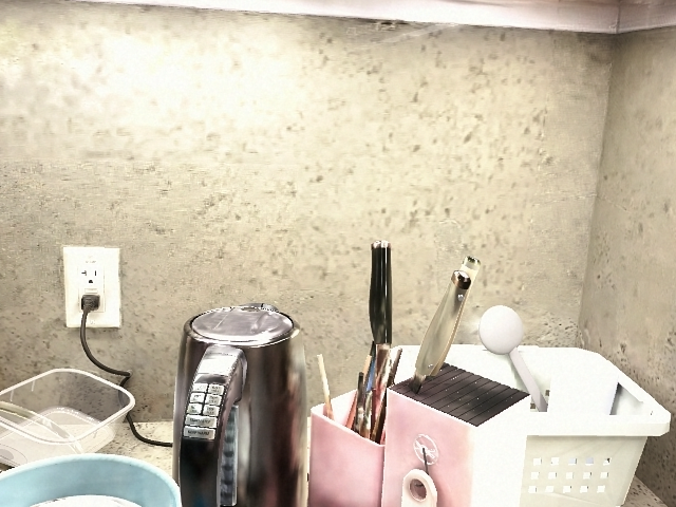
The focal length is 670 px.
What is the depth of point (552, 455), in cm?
79.4
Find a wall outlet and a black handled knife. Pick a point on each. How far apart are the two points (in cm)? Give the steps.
Wall outlet: at (83, 262), depth: about 90.8 cm
Black handled knife: at (381, 331), depth: about 72.3 cm
Offset in the image plane: about 39.9 cm
Depth offset = 90.8 - 72.3 = 18.5 cm
Distance = sqrt(offset in the image plane^2 + depth offset^2) = sqrt(39.9^2 + 18.5^2) = 44.0 cm
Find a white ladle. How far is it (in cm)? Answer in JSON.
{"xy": [504, 327], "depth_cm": 95.5}
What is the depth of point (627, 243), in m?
0.920
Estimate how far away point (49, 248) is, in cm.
90.2
